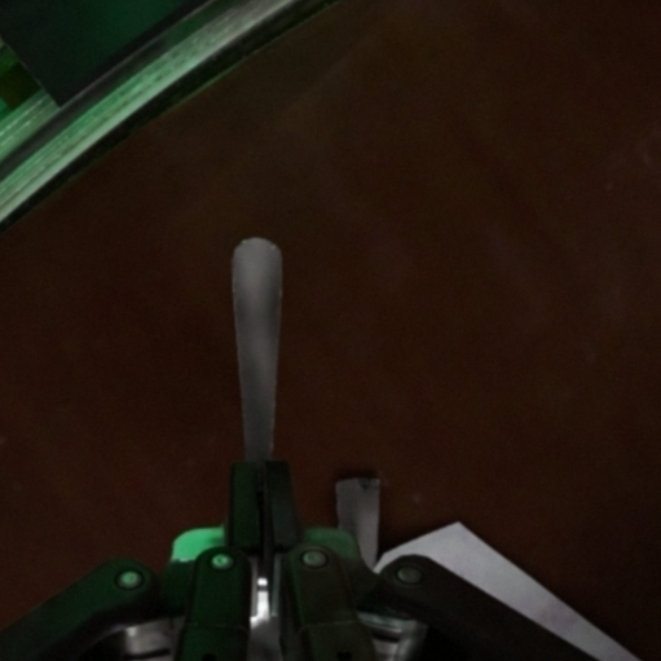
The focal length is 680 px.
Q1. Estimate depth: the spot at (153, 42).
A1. 10.8 in.

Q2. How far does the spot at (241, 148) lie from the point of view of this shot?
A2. 10.7 in.

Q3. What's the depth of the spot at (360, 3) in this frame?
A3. 11.1 in.

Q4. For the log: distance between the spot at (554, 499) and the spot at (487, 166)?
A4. 5.9 in.

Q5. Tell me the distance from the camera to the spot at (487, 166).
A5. 11.4 in.

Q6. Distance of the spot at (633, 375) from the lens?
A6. 11.7 in.

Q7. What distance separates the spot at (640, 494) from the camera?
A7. 11.7 in.

